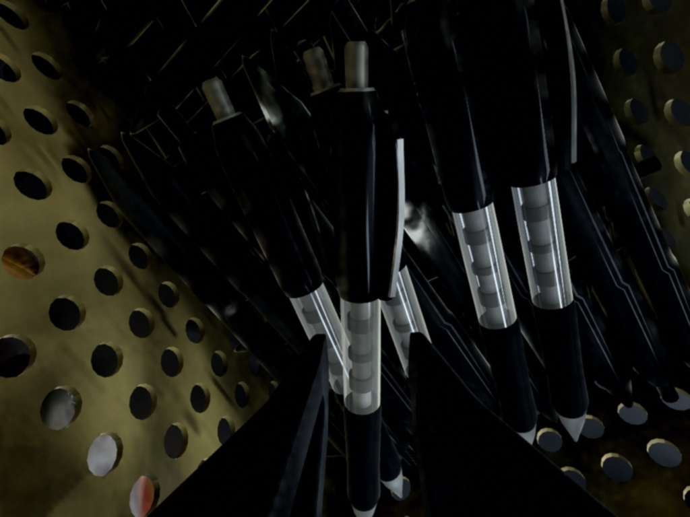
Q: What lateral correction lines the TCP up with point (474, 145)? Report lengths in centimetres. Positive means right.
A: 2.3
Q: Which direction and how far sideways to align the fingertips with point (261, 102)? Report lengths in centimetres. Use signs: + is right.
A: -2.7
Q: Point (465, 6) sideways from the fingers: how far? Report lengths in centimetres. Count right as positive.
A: 2.1
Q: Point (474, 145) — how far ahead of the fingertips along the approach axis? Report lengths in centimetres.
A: 1.5
